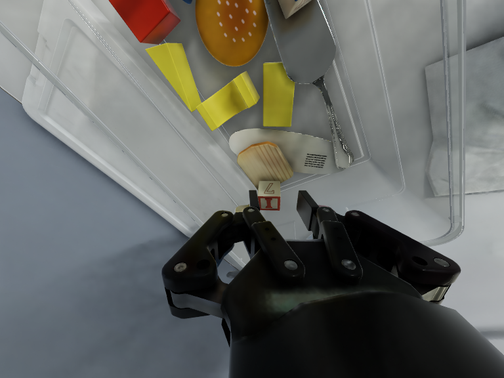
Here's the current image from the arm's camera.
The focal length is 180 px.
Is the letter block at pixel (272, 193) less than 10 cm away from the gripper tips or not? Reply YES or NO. YES.
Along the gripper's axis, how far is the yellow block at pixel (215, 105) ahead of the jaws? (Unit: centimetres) 6.2 cm along the approach axis.
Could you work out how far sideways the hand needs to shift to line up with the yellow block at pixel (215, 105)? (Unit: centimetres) It's 6.1 cm left.
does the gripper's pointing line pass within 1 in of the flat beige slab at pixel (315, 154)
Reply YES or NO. NO.
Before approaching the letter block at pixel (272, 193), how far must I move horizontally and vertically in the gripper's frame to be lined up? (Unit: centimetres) The gripper should go 0.6 cm right and 2.0 cm down.
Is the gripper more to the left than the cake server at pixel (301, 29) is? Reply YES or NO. YES.
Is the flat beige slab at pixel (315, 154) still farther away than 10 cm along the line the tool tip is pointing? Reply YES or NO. NO.
